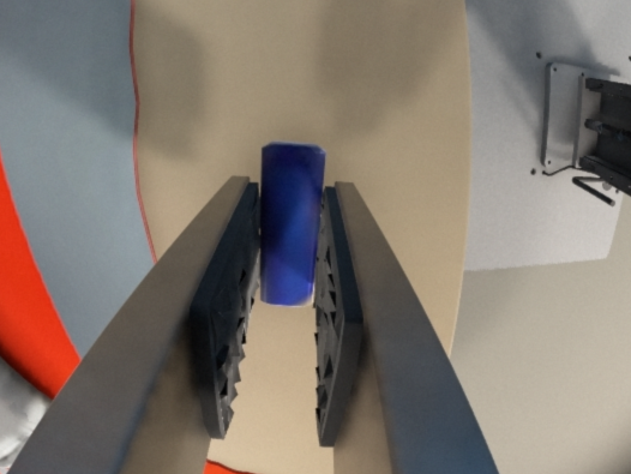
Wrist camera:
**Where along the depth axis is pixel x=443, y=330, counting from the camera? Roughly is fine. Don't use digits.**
Thirteen centimetres

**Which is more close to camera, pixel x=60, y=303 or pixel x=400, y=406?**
Pixel x=400, y=406

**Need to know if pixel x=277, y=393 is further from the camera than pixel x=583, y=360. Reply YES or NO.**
NO

